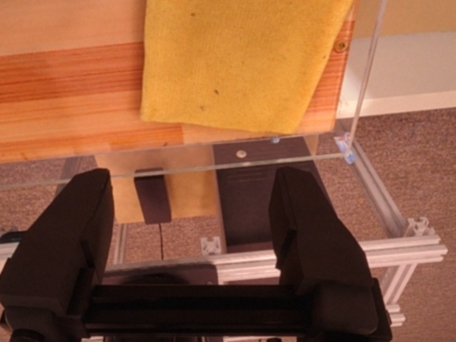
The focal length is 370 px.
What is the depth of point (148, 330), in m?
0.10
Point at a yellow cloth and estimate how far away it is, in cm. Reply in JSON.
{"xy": [231, 53], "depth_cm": 20.4}
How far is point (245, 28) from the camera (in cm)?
19.5
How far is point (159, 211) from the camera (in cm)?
78.1
